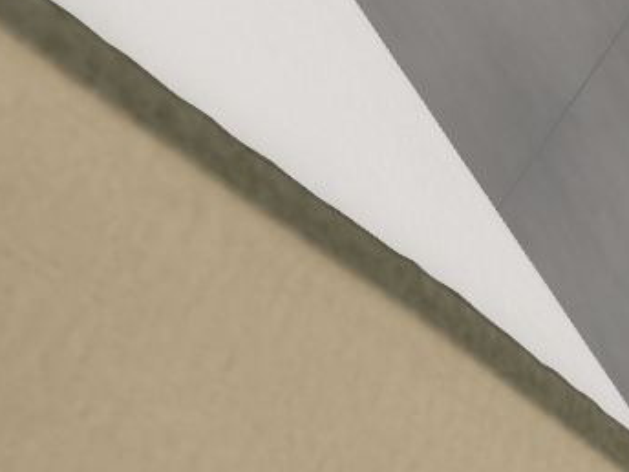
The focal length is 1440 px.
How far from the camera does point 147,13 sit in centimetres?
25.3

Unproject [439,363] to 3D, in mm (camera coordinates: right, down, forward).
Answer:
(25, 26, 288)

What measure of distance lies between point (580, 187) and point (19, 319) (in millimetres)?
1419

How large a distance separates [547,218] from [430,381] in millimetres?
1296

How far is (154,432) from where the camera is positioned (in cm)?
24.3

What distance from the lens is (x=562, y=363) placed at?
320 mm

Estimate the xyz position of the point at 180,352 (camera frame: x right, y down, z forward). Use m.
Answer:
(-0.023, 0.020, 0.247)

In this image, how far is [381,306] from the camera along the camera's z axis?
279mm

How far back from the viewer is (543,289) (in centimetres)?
31.8

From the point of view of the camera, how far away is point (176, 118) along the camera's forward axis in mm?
251

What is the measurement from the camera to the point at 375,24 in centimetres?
141.2

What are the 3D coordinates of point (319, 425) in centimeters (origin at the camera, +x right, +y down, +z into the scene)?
(0.1, 3.5, 26.7)

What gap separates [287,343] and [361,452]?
1.08 inches

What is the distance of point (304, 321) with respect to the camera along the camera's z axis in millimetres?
266

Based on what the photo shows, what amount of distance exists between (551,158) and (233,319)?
1350mm

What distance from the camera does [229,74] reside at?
0.264m
